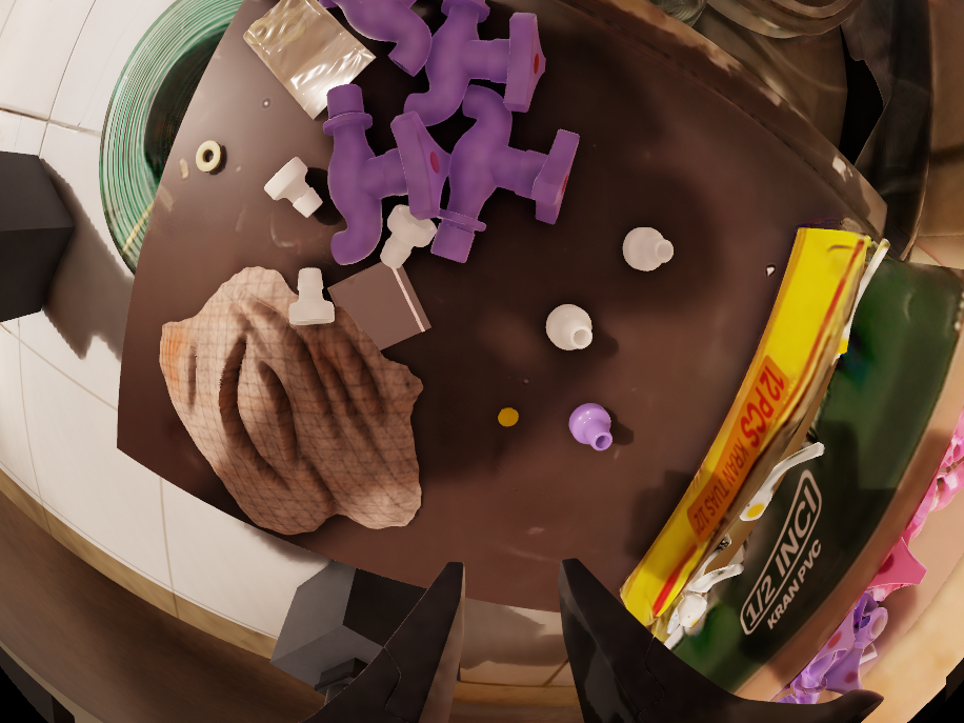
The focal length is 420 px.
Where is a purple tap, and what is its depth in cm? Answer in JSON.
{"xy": [420, 180], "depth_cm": 17.7}
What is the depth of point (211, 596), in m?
0.397
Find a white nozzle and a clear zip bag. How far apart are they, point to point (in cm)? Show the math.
White nozzle: at (305, 305), depth: about 19.8 cm
Clear zip bag: at (375, 302), depth: about 22.3 cm
Difference in the image plane: about 3.0 cm
Depth difference = 22.3 - 19.8 = 2.5 cm
Straight-line distance = sqrt(difference in the image plane^2 + depth difference^2) = sqrt(3.0^2 + 2.5^2) = 3.9 cm
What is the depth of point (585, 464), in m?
0.252
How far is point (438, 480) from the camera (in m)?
0.245
